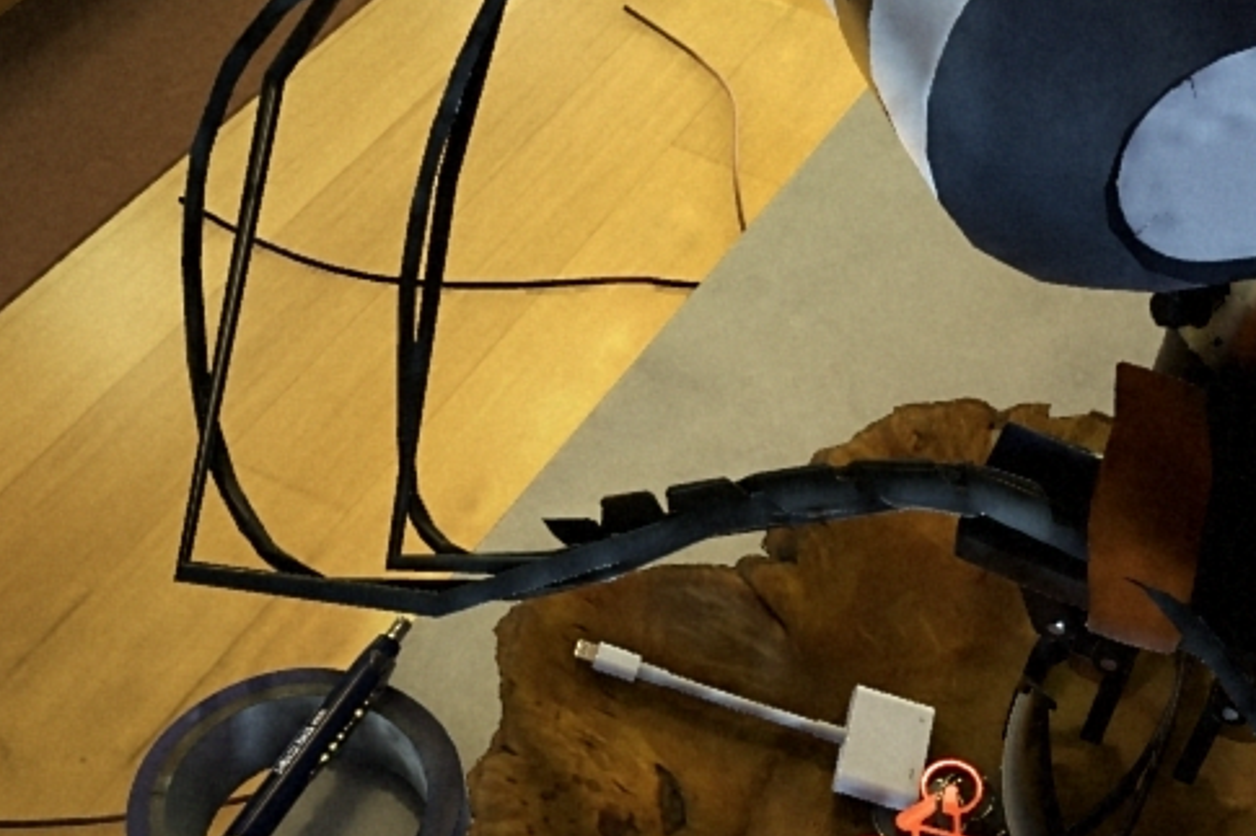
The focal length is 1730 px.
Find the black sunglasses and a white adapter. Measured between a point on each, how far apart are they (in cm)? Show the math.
Black sunglasses: pixel (1021, 775), depth ≈ 52.1 cm
White adapter: pixel (886, 720), depth ≈ 54.7 cm
Difference in the image plane ≈ 4.3 cm
Depth difference = 54.7 - 52.1 = 2.6 cm
Straight-line distance = √(difference in the image plane² + depth difference²) = √(4.3² + 2.6²) = 5.0 cm
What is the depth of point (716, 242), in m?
1.832
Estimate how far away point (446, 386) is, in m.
1.664
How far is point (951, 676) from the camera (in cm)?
57.6
